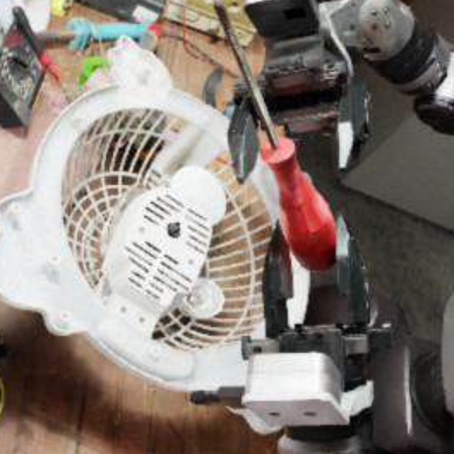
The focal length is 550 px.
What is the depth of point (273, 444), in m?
0.473
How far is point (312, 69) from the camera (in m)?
0.341
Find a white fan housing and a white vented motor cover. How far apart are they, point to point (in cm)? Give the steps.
White fan housing: at (24, 242), depth ≈ 33.3 cm
White vented motor cover: at (197, 204), depth ≈ 49.3 cm
Difference across the image ≈ 10.5 cm
Depth difference = 49.3 − 33.3 = 16.0 cm
Straight-line distance = √(difference across the image² + depth difference²) = √(10.5² + 16.0²) = 19.1 cm
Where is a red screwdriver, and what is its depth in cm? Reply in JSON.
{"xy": [317, 232], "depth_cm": 32.6}
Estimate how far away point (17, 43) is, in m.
0.491
